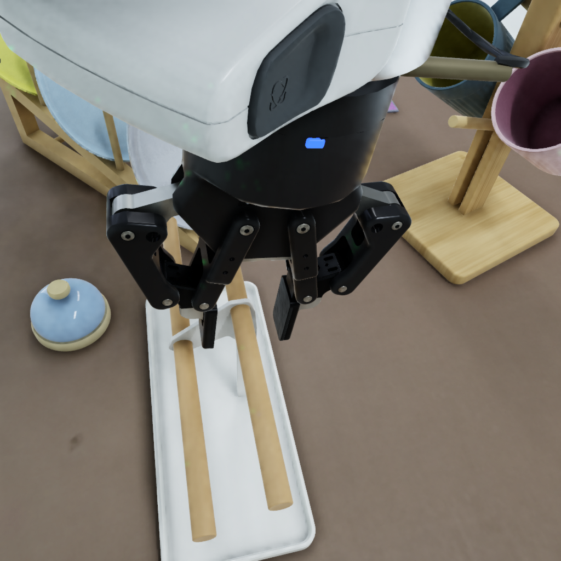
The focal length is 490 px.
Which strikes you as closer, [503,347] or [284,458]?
[284,458]

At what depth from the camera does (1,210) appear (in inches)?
20.89

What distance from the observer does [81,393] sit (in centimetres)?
40.3

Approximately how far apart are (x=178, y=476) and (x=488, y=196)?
1.486 ft

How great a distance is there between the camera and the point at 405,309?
47.9 centimetres

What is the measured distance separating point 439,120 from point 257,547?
1.965 feet

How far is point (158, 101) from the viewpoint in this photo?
92mm

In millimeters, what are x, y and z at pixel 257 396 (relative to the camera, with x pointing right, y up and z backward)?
(-12, -64, -268)

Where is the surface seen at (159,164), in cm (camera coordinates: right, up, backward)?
(-11.2, 10.8, -45.1)

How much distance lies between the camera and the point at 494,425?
408mm

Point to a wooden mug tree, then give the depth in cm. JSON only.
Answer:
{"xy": [469, 213], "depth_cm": 55.0}

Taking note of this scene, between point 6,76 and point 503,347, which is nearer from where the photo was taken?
point 503,347

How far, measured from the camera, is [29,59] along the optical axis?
0.351 feet

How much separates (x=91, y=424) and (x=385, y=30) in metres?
0.366

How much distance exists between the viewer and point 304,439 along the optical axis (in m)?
0.391

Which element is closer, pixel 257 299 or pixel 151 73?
pixel 151 73

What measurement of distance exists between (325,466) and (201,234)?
24.3 centimetres

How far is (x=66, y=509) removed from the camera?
1.139ft
